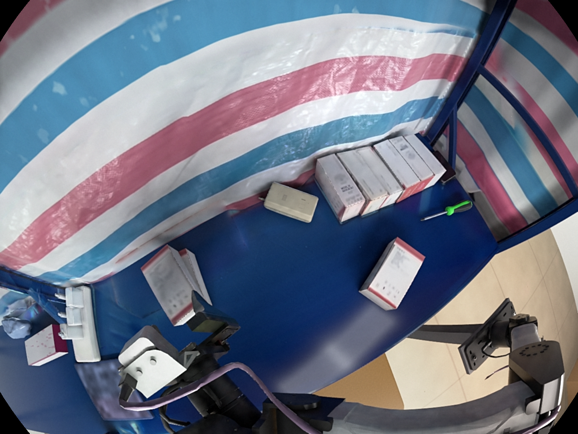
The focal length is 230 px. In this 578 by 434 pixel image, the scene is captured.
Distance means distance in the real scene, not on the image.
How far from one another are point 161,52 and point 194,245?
0.387 metres

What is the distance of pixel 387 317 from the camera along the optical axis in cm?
40.4

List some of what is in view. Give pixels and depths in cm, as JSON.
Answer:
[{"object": "white power strip", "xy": [78, 299], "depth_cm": 35.6}, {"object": "white box", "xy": [406, 263], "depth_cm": 40.1}]

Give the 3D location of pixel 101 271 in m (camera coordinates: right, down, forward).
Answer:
(-0.424, 0.124, 0.396)

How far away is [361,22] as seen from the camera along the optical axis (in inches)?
9.18

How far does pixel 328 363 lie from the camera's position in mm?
373

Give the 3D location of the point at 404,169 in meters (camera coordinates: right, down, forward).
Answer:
(0.253, -0.103, 0.459)

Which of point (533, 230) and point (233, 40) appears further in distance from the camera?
point (533, 230)

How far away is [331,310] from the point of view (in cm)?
41.5

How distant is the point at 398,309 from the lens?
41.0 centimetres

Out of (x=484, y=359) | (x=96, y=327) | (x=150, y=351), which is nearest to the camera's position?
(x=150, y=351)

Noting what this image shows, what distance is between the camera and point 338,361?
374 mm

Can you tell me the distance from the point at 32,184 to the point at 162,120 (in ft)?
0.661

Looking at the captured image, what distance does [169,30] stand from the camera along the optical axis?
0.476ft

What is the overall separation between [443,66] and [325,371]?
2.263 ft

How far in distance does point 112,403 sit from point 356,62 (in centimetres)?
84.7

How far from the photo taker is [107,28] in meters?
0.110

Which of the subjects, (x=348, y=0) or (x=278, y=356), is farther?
(x=278, y=356)
